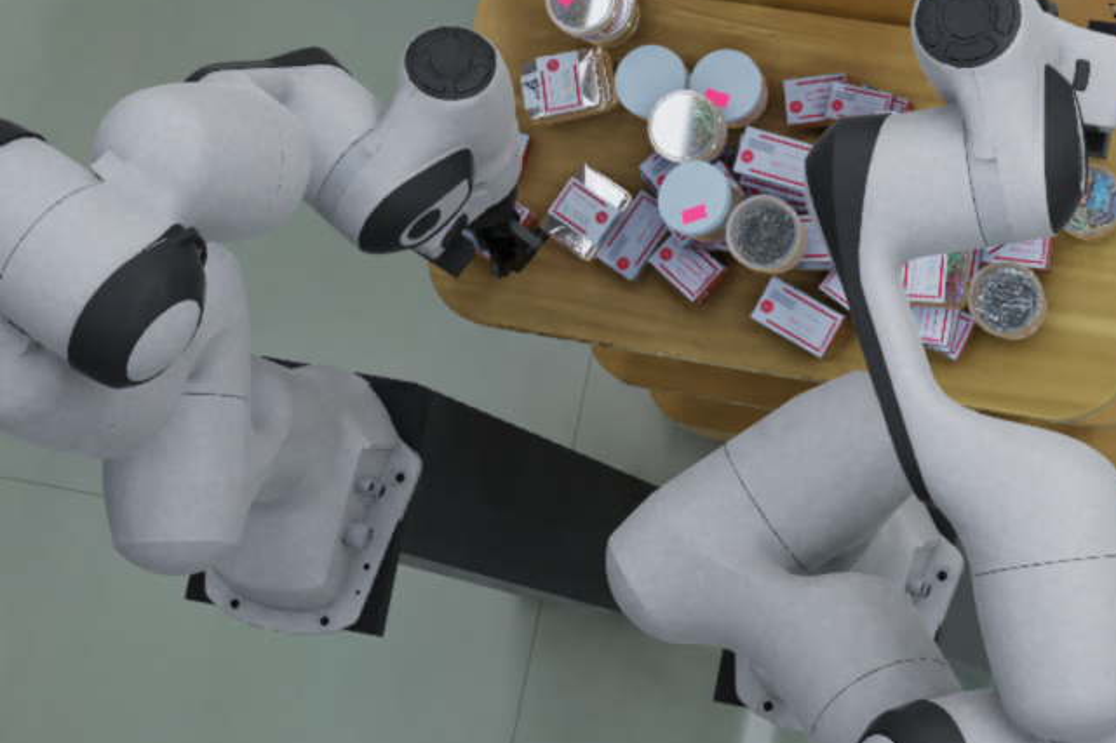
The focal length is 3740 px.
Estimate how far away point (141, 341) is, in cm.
244.8
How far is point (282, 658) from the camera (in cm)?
407.7
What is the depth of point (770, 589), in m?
2.594
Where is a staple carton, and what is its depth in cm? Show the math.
Position in the image: (794, 303)
Opposite edges: (761, 296), (835, 338)
Size in pixels = sqrt((835 - 761)^2 + (338 - 296)^2) = 85 px
Actual size: about 7.0 cm
Distance from the camera = focal length * actual size / size in pixels = 3740 * 7.0 / 85 = 308.0 cm
